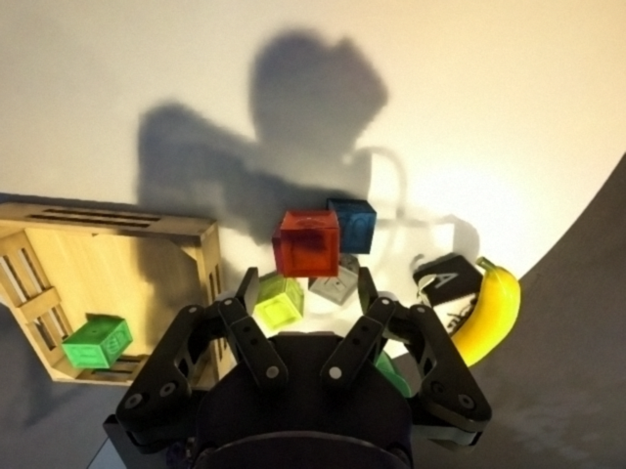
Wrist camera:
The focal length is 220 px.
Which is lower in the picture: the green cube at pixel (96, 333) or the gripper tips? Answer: the green cube at pixel (96, 333)
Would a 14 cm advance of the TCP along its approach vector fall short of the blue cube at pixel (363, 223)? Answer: no
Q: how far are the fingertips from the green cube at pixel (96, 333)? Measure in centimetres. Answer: 39.7 cm
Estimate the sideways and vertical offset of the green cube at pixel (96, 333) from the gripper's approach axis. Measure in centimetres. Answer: left: 33.9 cm, down: 18.4 cm
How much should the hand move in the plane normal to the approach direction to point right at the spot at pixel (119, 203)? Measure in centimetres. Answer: left: 25.9 cm, up: 1.7 cm
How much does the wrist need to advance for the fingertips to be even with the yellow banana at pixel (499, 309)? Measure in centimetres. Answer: 2.8 cm
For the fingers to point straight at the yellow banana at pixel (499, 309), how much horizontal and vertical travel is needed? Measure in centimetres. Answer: right: 20.7 cm, down: 7.0 cm
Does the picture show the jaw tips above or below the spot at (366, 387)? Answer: above
